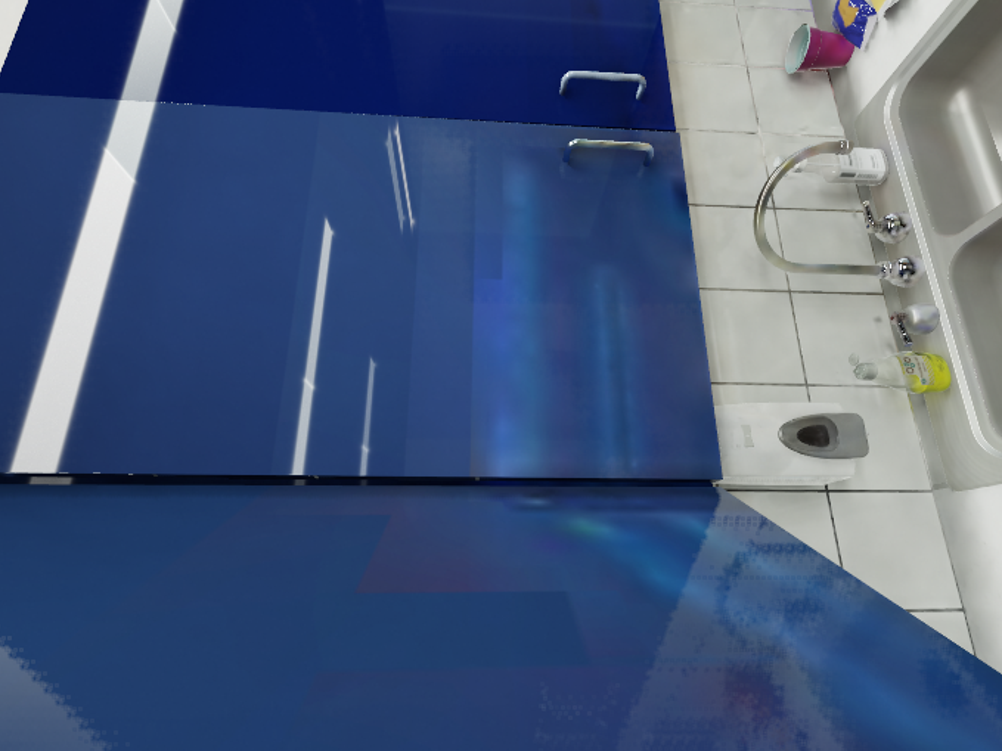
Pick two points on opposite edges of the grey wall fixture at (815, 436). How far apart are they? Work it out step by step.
True span ≈ 14.3 cm
Endpoints: (777, 436), (867, 436)
Apparent span = 867 − 777 = 90 px
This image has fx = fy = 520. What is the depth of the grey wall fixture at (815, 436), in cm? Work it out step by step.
Distance from the camera = focal length × true span ÷ apparent span = 520 × 14.3 ÷ 90 = 82.6 cm
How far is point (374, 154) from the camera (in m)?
0.624
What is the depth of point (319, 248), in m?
0.580
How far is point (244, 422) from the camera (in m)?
0.514
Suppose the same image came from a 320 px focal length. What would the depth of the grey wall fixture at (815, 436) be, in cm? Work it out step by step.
Distance from the camera = focal length × true span ÷ apparent span = 320 × 14.3 ÷ 90 = 50.8 cm
